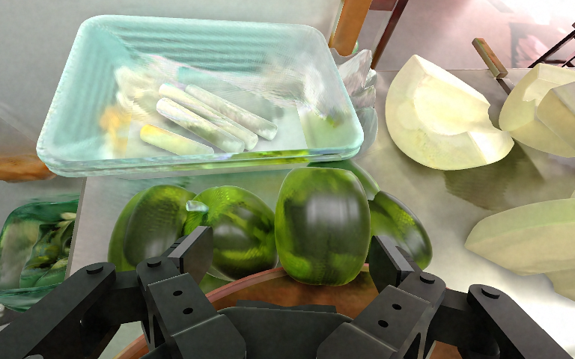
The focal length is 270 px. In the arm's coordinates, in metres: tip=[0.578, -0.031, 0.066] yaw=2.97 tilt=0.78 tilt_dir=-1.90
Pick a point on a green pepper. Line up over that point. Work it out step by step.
Green pepper: at (327, 206)
Where the gripper would land: (274, 276)
Offset right in the picture ≈ 0.032 m
Offset up in the picture ≈ 0.044 m
Picture right, in the arm's axes = (cos(yaw), sin(yaw)) = (cos(2.97), sin(2.97)) = (-0.985, 0.171)
Picture up, in the arm's axes = (-sin(yaw), cos(yaw)) = (-0.171, -0.985)
Move = offset right * picture right + offset up * picture up = 0.032 * (-0.985, 0.171) + 0.044 * (-0.171, -0.985) = (-0.039, -0.038) m
Goal = tip + move = (0.578, -0.031) + (-0.039, -0.038) = (0.539, -0.069) m
Length of the move = sqrt((-0.039)^2 + (-0.038)^2) = 0.054 m
Lined up before moving (within 0.02 m)? 0.054 >= 0.02, so no
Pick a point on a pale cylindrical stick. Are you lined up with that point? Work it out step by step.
Pale cylindrical stick: at (164, 105)
Where the gripper would land: (274, 276)
Offset right in the picture ≈ -0.163 m
Offset up in the picture ≈ 0.213 m
Picture right, in the arm's axes = (cos(yaw), sin(yaw)) = (cos(2.97), sin(2.97)) = (-0.985, 0.171)
Picture up, in the arm's axes = (-sin(yaw), cos(yaw)) = (-0.171, -0.985)
Move = offset right * picture right + offset up * picture up = -0.163 * (-0.985, 0.171) + 0.213 * (-0.171, -0.985) = (0.124, -0.238) m
Goal = tip + move = (0.578, -0.031) + (0.124, -0.238) = (0.702, -0.269) m
Length of the move = sqrt(0.124^2 + (-0.238)^2) = 0.268 m
Lined up (within 0.02 m)? 0.268 >= 0.02, so no
